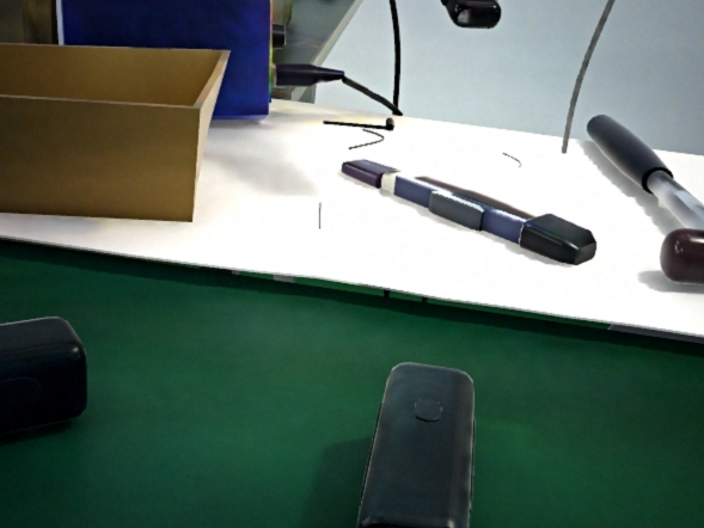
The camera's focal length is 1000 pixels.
What's the camera's distance to the grey hanging cable @ 568,121?
55.6 centimeters
At what distance from the camera does the open brown box @ 104,105 appear?
49.5 centimeters
What depth does the camera see the black rectangular block @ 428,507 at?
28.2 centimeters
Estimate, in the real 3D scene, the distance from the black cord @ 397,111 to the black rectangular block @ 428,507.
53.1 centimeters
depth from camera for the black cord @ 397,111
77.9 centimeters
Point 171,413 or point 209,94, which one's closer?
point 171,413
Camera-wise, point 415,364 or point 359,522, which is closer?
point 359,522
What's the distance between point 415,364 and the grey hanging cable @ 568,121?
24.9 centimeters
